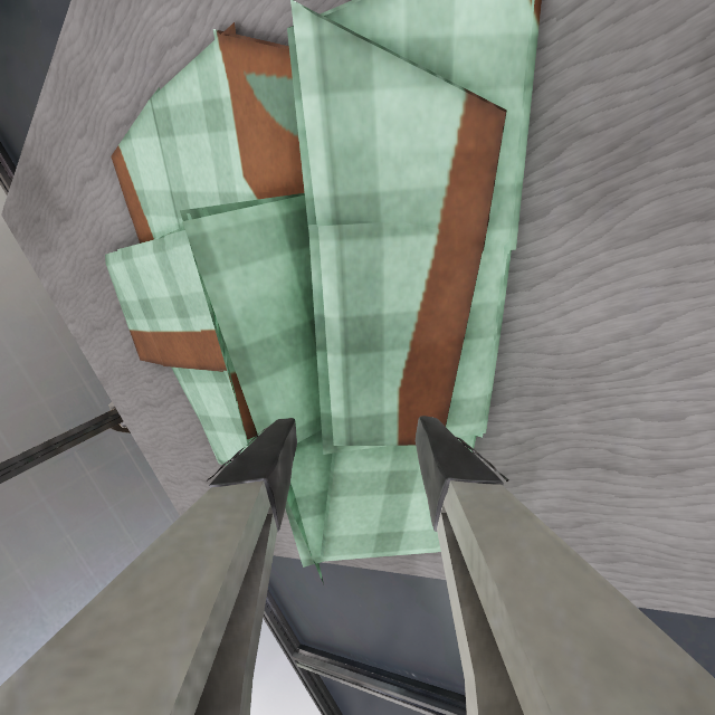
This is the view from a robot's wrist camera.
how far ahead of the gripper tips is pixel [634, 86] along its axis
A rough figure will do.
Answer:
Ignoring sideways offset, pixel [634, 86] is ahead of the fingertips along the gripper's pointing direction by 6 cm.
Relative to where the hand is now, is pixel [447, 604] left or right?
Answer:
Pixel [447, 604] is positioned to the gripper's right.
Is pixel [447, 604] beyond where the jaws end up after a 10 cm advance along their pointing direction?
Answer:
No.
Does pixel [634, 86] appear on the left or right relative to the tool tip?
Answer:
In the photo, pixel [634, 86] is found to the right of the gripper.
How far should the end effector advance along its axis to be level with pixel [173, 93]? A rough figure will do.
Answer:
Counting only the direction the gripper points, pixel [173, 93] is ahead of the jaw tips by 16 cm.
